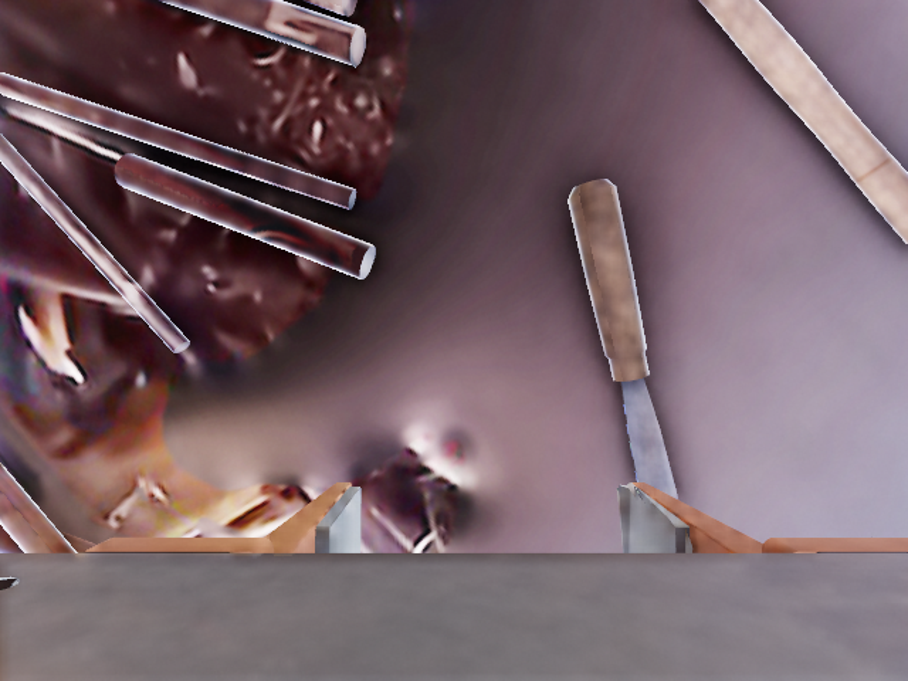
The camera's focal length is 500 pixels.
[request] Closer to the jaws, the cut cane near (283, 233) or is it point (257, 0)? Reply in plain English.
[reply] The cut cane near (283, 233), it's closer.
[request] Estimate the straight-line distance from the gripper tips to point (881, 199). Reply in plain English.
[reply] About 30.4 centimeters from point (881, 199).
[request] With respect to the gripper, is the wooden-handled blade located on the left or on the right? Reply in plain English.
[reply] Confirmed: right.
[request] What is the depth value of the wooden-handled blade? Reply in plain English.
[reply] Depth: 29.7 centimeters.
[request] Need to align with point (73, 219): what's my horizontal and vertical correction? Reply in plain English.
[reply] I'd say 28.0 centimeters left and 14.9 centimeters up.
